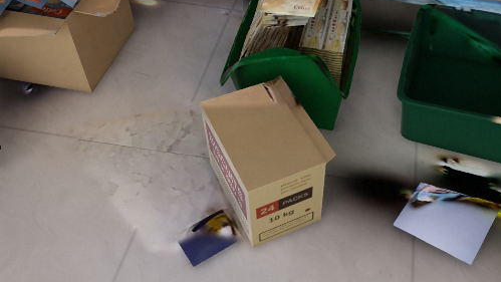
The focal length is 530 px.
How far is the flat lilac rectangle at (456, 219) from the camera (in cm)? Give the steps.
Actual size ≈ 18.1 cm
Endpoints: (411, 196), (485, 234)
Size in pixels = √((485 - 411)² + (234 - 196)²) = 83 px
Depth = focal length · actual size / size in pixels = 530 · 18.1 / 83 = 115.6 cm
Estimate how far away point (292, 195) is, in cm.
108.0
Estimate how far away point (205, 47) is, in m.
1.595
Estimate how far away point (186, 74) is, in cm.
151.1
